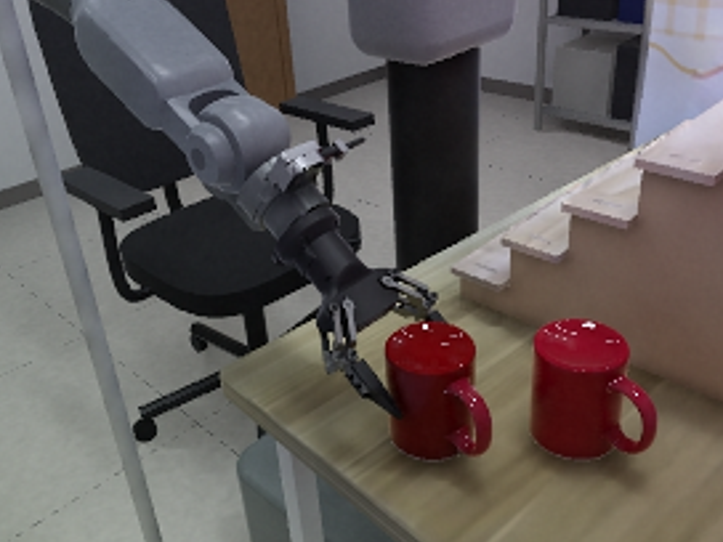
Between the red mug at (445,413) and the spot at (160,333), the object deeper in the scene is the spot at (160,333).
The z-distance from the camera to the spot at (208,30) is 1.72 meters.
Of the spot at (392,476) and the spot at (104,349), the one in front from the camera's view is the spot at (392,476).
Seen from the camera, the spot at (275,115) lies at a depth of 0.71 meters.
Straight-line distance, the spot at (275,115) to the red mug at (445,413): 0.32 meters.
